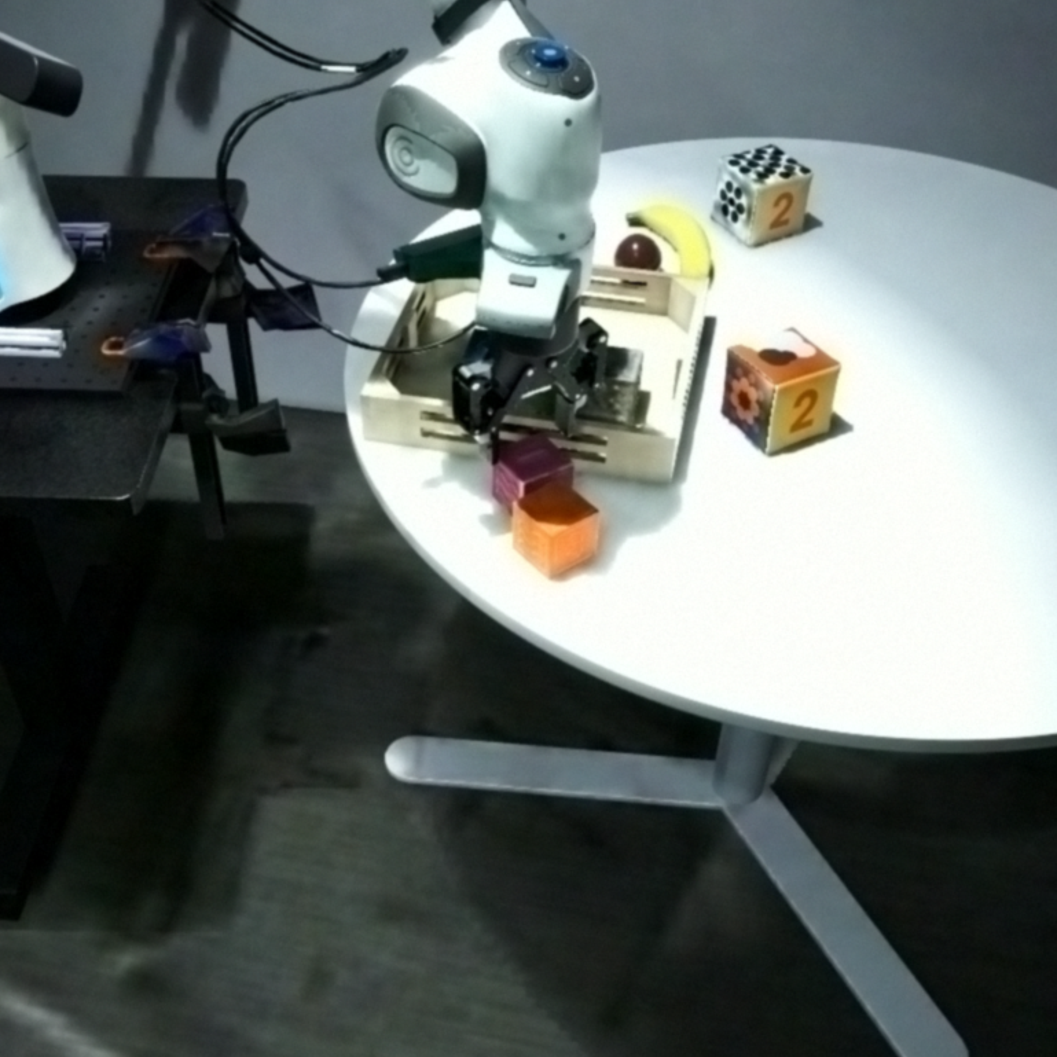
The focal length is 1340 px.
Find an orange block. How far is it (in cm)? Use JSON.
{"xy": [561, 513], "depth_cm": 113.2}
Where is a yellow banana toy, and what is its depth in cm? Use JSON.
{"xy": [671, 220], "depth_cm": 152.2}
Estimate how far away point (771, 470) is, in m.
1.255
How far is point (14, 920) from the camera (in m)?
1.738
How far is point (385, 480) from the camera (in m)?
1.249
